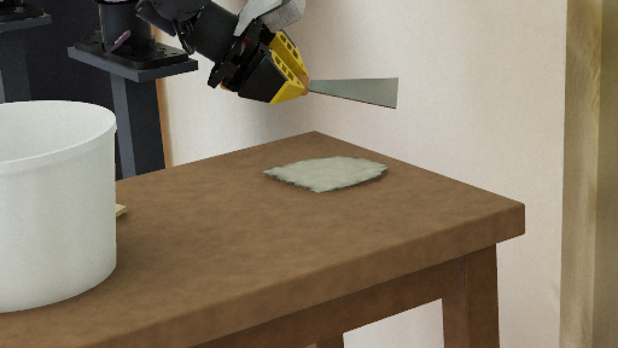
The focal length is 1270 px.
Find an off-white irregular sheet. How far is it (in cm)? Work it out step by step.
Pixel: (309, 175)
Opposite edges: (267, 175), (380, 175)
Size in the image = 380 - 267 = 113 px
Actual size ≈ 11.9 cm
Distance = focal length · actual size / size in the image = 1270 · 11.9 / 113 = 133.7 cm
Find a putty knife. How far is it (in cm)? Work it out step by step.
Pixel: (372, 94)
Opposite edges: (304, 89), (397, 93)
Size in the image = √((397 - 304)² + (93 - 89)²) = 93 px
Actual size ≈ 10.4 cm
Distance = focal length · actual size / size in the image = 1270 · 10.4 / 93 = 142.0 cm
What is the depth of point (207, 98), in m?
2.38
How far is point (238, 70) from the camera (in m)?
1.39
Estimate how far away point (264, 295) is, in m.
1.05
